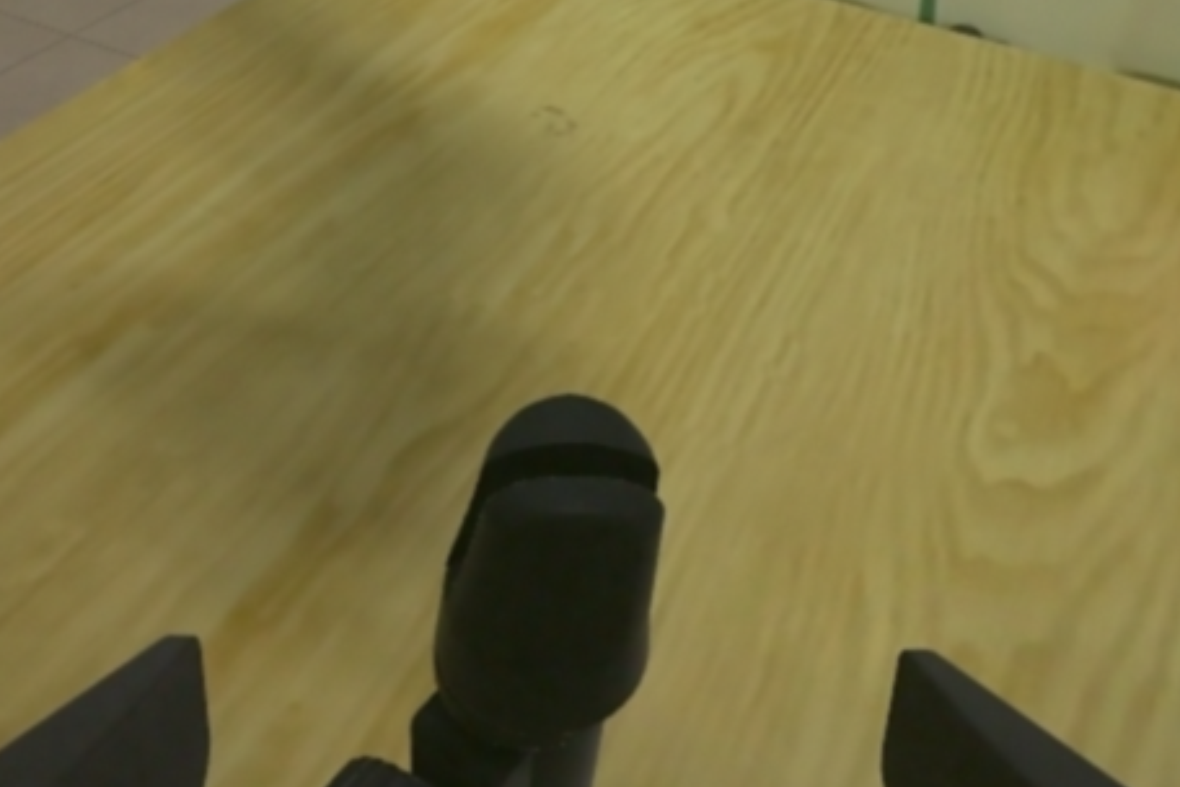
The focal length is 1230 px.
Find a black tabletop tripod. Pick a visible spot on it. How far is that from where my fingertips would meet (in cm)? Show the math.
Where the fingertips would meet: pixel (551, 695), depth ≈ 11.3 cm
Black tabletop tripod: pixel (490, 754), depth ≈ 13.6 cm
Ahead = object depth - fingertip depth = 13.6 - 11.3 = 2.3 cm
Right of the fingertips ≈ -0.7 cm
Down from the fingertips ≈ 1.4 cm
Straight-line distance = sqrt(ahead^2 + right^2 + down^2) = sqrt(2.3^2 + (-0.7)^2 + 1.4^2) = 2.8 cm
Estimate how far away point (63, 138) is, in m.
0.51
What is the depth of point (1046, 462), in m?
0.40
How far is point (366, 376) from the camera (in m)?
0.41
